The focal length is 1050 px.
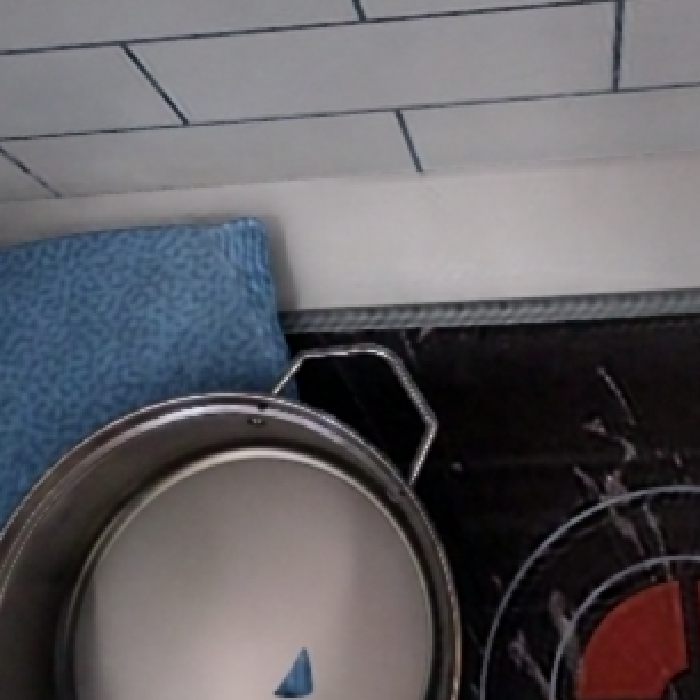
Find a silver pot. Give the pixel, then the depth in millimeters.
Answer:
[252, 527], 246 millimeters

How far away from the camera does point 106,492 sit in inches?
9.60

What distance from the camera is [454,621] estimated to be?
7.96 inches

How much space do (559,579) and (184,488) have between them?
0.088 m

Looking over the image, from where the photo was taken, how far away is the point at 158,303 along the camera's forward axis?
0.264 m

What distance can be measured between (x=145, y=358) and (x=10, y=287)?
4.3 centimetres

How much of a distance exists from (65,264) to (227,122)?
6.2 cm

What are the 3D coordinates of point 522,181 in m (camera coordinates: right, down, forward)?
(0.044, -0.043, 0.262)

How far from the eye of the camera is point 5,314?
27.3cm

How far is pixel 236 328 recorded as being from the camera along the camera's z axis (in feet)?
0.841

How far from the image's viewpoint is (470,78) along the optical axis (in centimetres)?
22.1

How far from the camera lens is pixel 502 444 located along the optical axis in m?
0.243

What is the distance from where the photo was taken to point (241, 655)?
24.0cm

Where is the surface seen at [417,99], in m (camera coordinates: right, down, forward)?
(0.015, -0.056, 0.230)

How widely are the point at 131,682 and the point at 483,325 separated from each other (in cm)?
11.1
